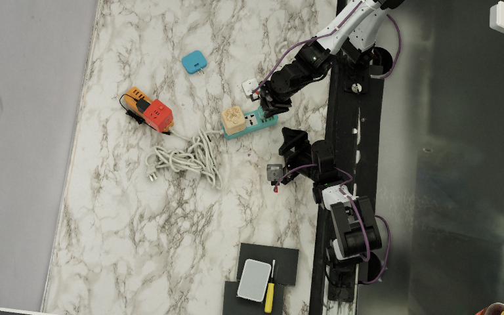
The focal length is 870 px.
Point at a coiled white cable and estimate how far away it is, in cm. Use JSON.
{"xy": [175, 165], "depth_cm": 241.9}
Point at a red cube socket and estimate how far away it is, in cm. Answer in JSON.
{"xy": [163, 115], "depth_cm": 241.0}
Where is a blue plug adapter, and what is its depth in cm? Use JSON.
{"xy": [193, 60], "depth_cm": 254.3}
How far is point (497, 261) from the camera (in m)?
2.364
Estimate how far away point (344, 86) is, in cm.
252.0
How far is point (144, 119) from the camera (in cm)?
250.1
